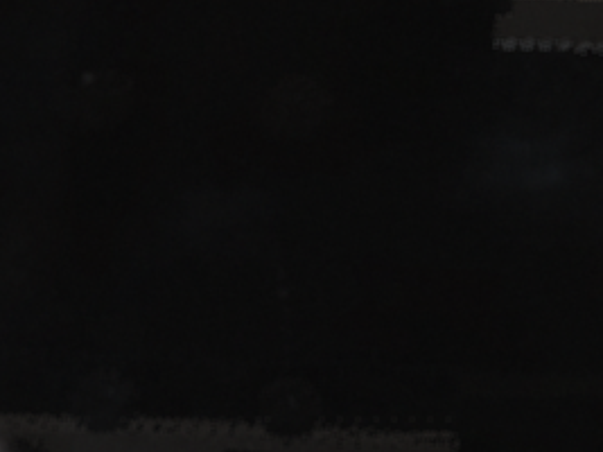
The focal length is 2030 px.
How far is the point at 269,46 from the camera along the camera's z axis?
0.084m

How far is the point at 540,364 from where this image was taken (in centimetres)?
8.8

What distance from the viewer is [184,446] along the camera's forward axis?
0.300 ft

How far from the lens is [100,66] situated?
0.085 meters

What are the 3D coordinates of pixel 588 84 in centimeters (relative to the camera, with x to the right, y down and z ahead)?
(1.2, -0.6, 8.3)

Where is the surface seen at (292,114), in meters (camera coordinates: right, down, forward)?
(0.000, -0.005, 0.085)

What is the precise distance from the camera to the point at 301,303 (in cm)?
8.8

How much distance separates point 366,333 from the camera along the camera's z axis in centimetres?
8.8

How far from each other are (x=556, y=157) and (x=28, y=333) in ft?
0.080

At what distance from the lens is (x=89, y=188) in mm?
87

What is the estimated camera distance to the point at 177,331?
8.9 cm

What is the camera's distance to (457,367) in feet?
0.291

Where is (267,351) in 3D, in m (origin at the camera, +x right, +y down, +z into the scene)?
(-0.001, 0.005, 0.089)
